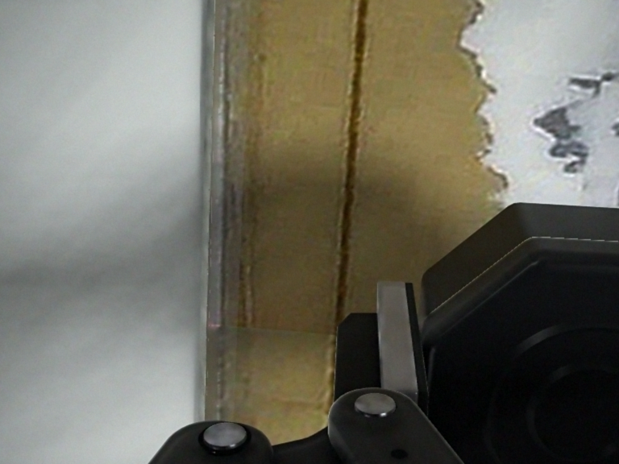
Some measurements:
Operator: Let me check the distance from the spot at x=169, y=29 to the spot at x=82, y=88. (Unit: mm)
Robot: Around 23 millimeters
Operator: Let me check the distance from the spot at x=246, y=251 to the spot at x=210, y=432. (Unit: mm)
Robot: Around 99 millimeters
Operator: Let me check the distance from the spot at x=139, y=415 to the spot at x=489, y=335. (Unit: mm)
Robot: Around 120 millimeters
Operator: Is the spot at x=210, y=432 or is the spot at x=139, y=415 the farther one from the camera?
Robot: The spot at x=139, y=415
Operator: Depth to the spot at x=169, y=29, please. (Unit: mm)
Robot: Around 197 millimeters
